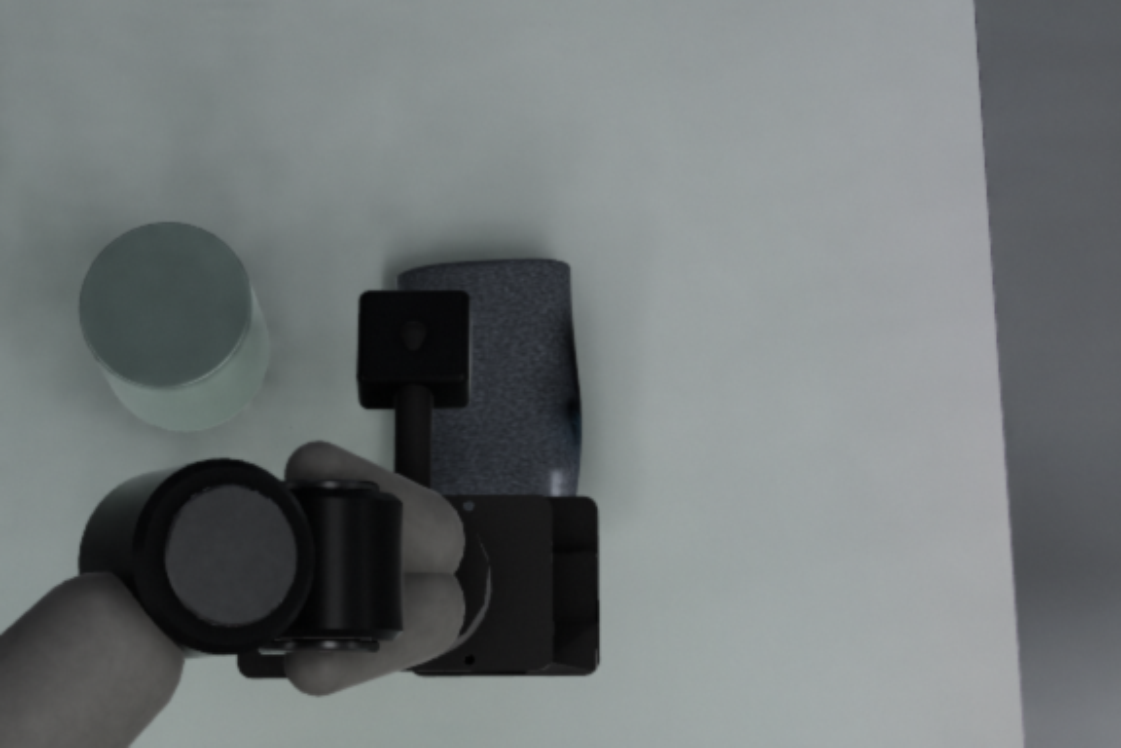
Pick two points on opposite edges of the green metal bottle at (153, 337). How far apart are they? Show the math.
Actual size ≈ 7.0 cm
Opposite edges: (99, 365), (252, 288)
Size in the image = √((252 − 99)² + (365 − 288)²) = 171 px
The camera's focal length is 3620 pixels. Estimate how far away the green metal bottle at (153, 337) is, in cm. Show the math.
Distance = focal length × actual size ÷ size in the image = 3620 × 7.0 ÷ 171 = 148.2 cm
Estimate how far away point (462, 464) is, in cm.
156.0
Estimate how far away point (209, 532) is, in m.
1.167
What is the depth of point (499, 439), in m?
1.567
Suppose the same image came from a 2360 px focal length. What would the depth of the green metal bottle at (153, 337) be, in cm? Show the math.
Distance = focal length × actual size ÷ size in the image = 2360 × 7.0 ÷ 171 = 96.6 cm
